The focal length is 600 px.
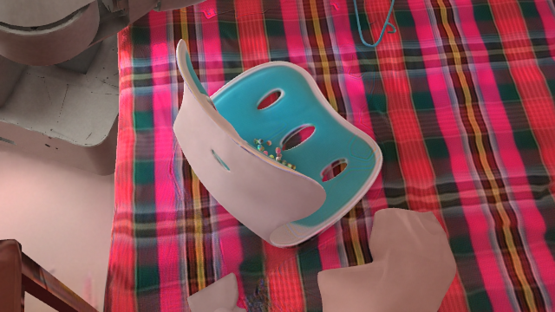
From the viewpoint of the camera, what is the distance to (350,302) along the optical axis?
1042 millimetres

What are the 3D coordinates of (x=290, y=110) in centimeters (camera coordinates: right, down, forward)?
(2.5, -9.1, 120.1)

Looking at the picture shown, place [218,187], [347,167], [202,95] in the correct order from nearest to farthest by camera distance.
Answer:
[202,95], [218,187], [347,167]

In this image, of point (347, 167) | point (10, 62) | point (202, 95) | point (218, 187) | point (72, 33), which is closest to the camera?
point (72, 33)

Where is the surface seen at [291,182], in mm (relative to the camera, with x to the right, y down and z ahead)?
(21, 39, 889)

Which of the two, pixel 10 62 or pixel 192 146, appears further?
pixel 10 62

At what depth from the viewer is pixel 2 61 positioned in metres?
1.433

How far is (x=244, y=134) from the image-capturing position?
117.2cm

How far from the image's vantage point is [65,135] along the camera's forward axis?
1.475 m

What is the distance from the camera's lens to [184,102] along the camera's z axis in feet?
3.473

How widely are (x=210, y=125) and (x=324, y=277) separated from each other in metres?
0.339

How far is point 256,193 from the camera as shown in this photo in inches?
38.33

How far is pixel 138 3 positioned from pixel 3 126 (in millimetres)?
1044

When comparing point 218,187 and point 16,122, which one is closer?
point 218,187

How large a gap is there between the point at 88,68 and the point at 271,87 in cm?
59.5

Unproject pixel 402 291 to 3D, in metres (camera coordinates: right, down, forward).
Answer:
(0.218, 0.236, 1.050)

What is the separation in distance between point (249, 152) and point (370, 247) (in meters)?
0.373

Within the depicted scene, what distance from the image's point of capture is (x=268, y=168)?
89.5 cm

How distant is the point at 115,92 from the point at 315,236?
718 millimetres

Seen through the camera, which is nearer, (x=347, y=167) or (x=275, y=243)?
(x=275, y=243)

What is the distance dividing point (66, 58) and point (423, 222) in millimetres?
728

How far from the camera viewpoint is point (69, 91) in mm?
1526

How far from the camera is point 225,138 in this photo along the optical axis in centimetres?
95.0
